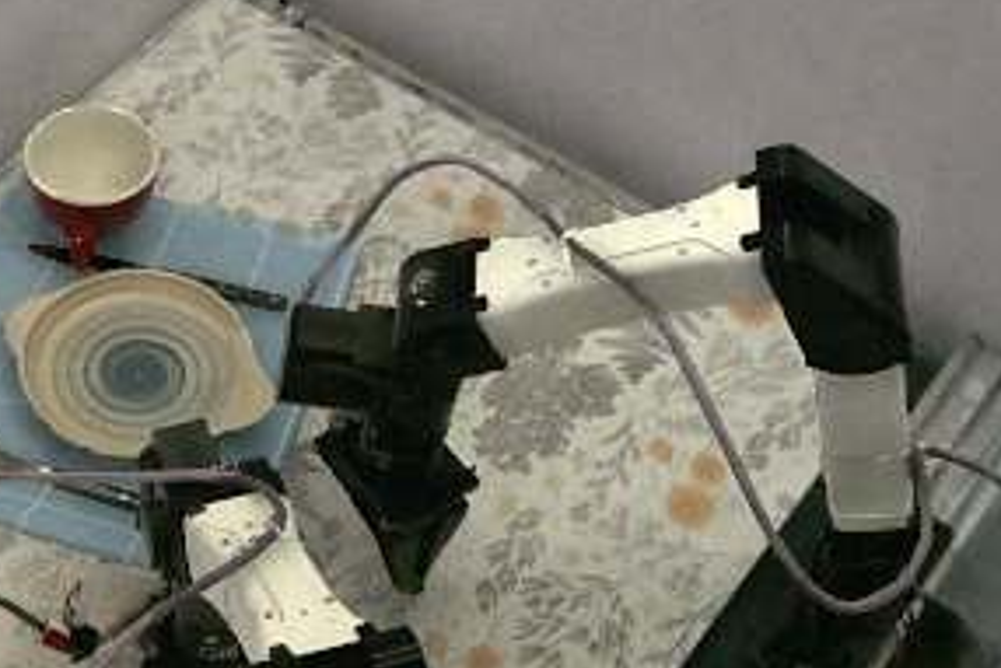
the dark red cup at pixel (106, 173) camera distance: 172 cm
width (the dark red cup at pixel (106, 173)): 12 cm
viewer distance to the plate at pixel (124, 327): 163 cm
